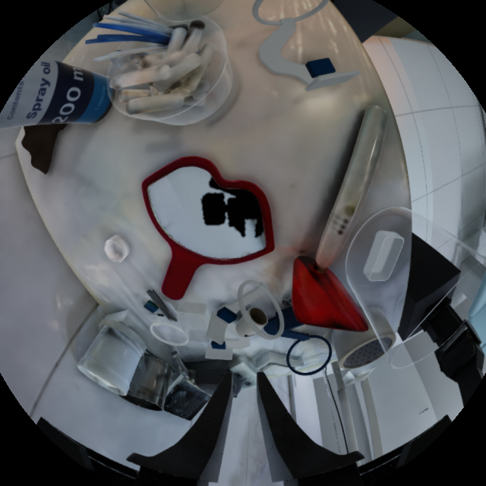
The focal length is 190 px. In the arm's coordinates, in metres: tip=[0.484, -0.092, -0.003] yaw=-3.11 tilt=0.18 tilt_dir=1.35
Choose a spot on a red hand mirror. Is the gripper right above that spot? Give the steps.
Red hand mirror: at (213, 235)
Where the gripper would land: (247, 319)
Gap right in the picture ≈ -0.033 m
Gap up in the picture ≈ 0.047 m
Picture right, in the arm's axes = (cos(yaw), sin(yaw)) = (cos(-3.11), sin(-3.11)) = (-1.000, -0.032)
Picture up, in the arm's axes = (-sin(yaw), cos(yaw)) = (0.032, -1.000)
Move = gap right * picture right + gap up * picture up = -0.033 * (-1.000, -0.032) + 0.047 * (0.032, -1.000) = (0.035, -0.046) m
Target = tip + move = (0.484, -0.092) + (0.035, -0.046) = (0.519, -0.138) m
Length of the move = sqrt(0.035^2 + (-0.046)^2) = 0.058 m
Lined up (within 0.02 m)? 0.058 >= 0.02, so no
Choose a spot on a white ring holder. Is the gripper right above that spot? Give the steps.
White ring holder: at (216, 321)
Where the gripper would land: (247, 319)
Gap right in the picture ≈ -0.037 m
Gap up in the picture ≈ -0.058 m
Picture right, in the arm's axes = (cos(yaw), sin(yaw)) = (cos(-3.11), sin(-3.11)) = (-1.000, -0.032)
Picture up, in the arm's axes = (-sin(yaw), cos(yaw)) = (0.032, -1.000)
Move = gap right * picture right + gap up * picture up = -0.037 * (-1.000, -0.032) + (-0.058) * (0.032, -1.000) = (0.035, 0.059) m
Target = tip + move = (0.484, -0.092) + (0.035, 0.059) = (0.519, -0.033) m
Length of the move = sqrt(0.035^2 + 0.059^2) = 0.069 m
Lined up (within 0.02 m)? 0.069 >= 0.02, so no
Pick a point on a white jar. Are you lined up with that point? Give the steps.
White jar: at (112, 348)
Where the gripper would land: (247, 319)
Gap right in the picture ≈ -0.177 m
Gap up in the picture ≈ -0.086 m
Picture right, in the arm's axes = (cos(yaw), sin(yaw)) = (cos(-3.11), sin(-3.11)) = (-1.000, -0.032)
Picture up, in the arm's axes = (-sin(yaw), cos(yaw)) = (0.032, -1.000)
Move = gap right * picture right + gap up * picture up = -0.177 * (-1.000, -0.032) + (-0.086) * (0.032, -1.000) = (0.174, 0.092) m
Target = tip + move = (0.484, -0.092) + (0.174, 0.092) = (0.658, 0.000) m
Length of the move = sqrt(0.174^2 + 0.092^2) = 0.197 m
Lined up (within 0.02 m)? 0.197 >= 0.02, so no
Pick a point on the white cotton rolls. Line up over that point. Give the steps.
White cotton rolls: at (165, 75)
Where the gripper would land: (247, 319)
Gap right in the picture ≈ -0.043 m
Gap up in the picture ≈ 0.166 m
Picture right, in the arm's axes = (cos(yaw), sin(yaw)) = (cos(-3.11), sin(-3.11)) = (-1.000, -0.032)
Picture up, in the arm's axes = (-sin(yaw), cos(yaw)) = (0.032, -1.000)
Move = gap right * picture right + gap up * picture up = -0.043 * (-1.000, -0.032) + 0.166 * (0.032, -1.000) = (0.048, -0.165) m
Target = tip + move = (0.484, -0.092) + (0.048, -0.165) = (0.532, -0.257) m
Length of the move = sqrt(0.048^2 + (-0.165)^2) = 0.172 m
Lined up before the move (within 0.02 m)? 0.172 >= 0.02, so no
